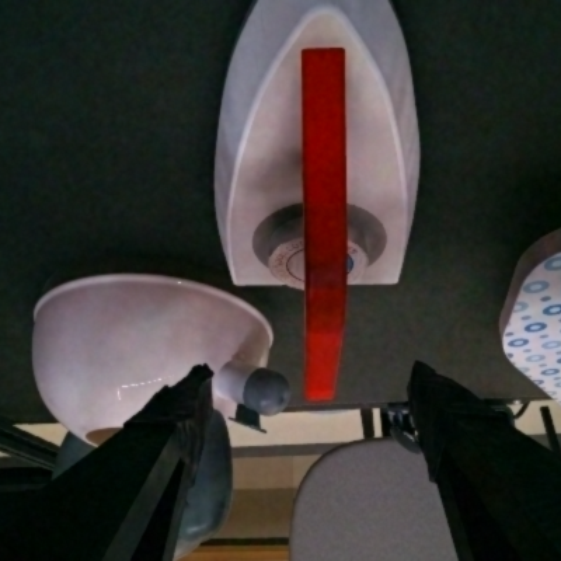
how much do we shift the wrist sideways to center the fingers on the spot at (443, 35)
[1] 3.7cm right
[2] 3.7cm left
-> [1] 3.7cm right
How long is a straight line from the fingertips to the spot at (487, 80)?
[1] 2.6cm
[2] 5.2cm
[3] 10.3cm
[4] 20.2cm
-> [3] 10.3cm
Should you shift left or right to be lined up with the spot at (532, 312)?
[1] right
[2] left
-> [1] right
